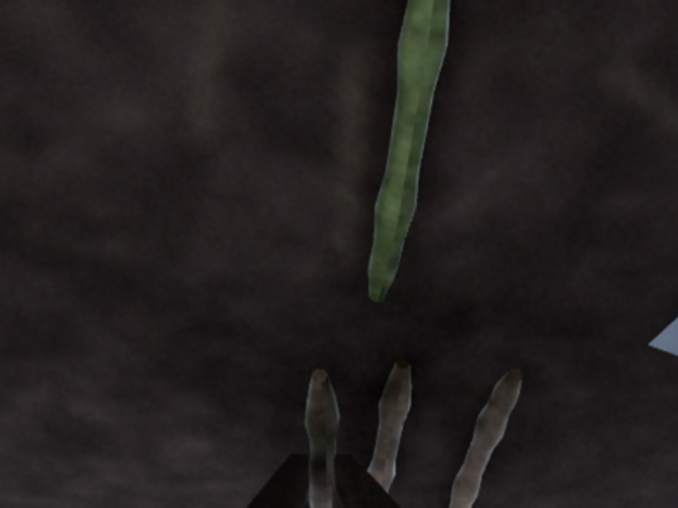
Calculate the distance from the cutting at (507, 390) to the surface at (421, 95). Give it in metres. 0.071m.
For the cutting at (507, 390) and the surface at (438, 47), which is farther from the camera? The cutting at (507, 390).
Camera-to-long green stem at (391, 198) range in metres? 0.112m.
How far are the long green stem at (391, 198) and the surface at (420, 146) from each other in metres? 0.010m.
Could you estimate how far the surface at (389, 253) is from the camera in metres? 0.120m.
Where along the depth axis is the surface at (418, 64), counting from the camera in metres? 0.096m.
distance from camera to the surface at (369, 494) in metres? 0.124m.
